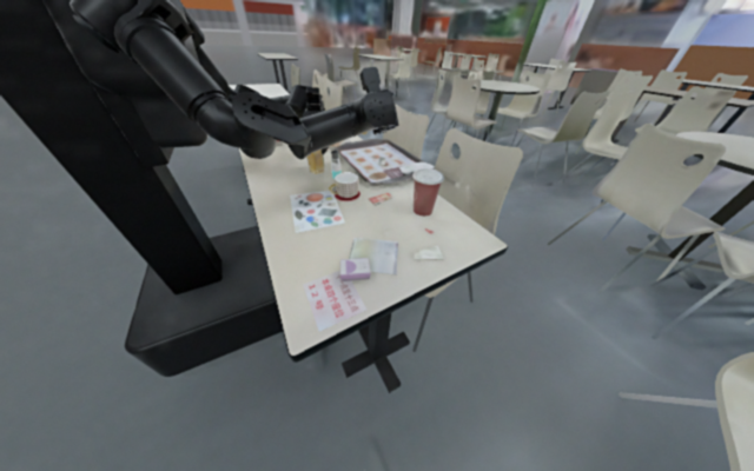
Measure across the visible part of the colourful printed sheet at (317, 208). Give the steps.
Physical span ~ 14.2 cm
Endpoints: (293, 214), (337, 205)
Apparent span = sqrt((337 - 293)**2 + (214 - 205)**2) = 45 px
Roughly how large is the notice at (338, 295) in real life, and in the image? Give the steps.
Physical span ~ 10.2 cm
Endpoints: (311, 308), (355, 287)
Apparent span = sqrt((355 - 311)**2 + (308 - 287)**2) = 49 px
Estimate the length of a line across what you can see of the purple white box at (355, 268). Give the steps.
Physical span ~ 6.8 cm
Endpoints: (339, 270), (369, 268)
Apparent span = sqrt((369 - 339)**2 + (270 - 268)**2) = 30 px
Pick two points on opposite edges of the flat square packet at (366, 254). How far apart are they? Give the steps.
Physical span ~ 12.0 cm
Endpoints: (350, 253), (396, 258)
Apparent span = sqrt((396 - 350)**2 + (258 - 253)**2) = 46 px
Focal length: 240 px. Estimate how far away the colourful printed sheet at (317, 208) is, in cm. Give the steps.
Depth = focal length * physical span / apparent span = 240 * 14.2 / 45 = 75.7 cm
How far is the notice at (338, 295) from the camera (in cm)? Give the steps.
Depth = focal length * physical span / apparent span = 240 * 10.2 / 49 = 50.0 cm
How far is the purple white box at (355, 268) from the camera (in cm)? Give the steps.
Depth = focal length * physical span / apparent span = 240 * 6.8 / 30 = 54.4 cm
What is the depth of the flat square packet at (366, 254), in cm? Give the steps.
Depth = focal length * physical span / apparent span = 240 * 12.0 / 46 = 62.6 cm
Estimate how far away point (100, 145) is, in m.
0.65
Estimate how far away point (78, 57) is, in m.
0.53
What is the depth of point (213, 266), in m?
1.02
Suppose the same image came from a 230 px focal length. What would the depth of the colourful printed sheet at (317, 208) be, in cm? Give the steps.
Depth = focal length * physical span / apparent span = 230 * 14.2 / 45 = 72.6 cm
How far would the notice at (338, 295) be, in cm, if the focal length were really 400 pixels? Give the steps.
Depth = focal length * physical span / apparent span = 400 * 10.2 / 49 = 83.3 cm
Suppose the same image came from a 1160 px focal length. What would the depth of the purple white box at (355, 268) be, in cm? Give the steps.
Depth = focal length * physical span / apparent span = 1160 * 6.8 / 30 = 262.9 cm
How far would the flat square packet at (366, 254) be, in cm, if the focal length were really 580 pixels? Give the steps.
Depth = focal length * physical span / apparent span = 580 * 12.0 / 46 = 151.3 cm
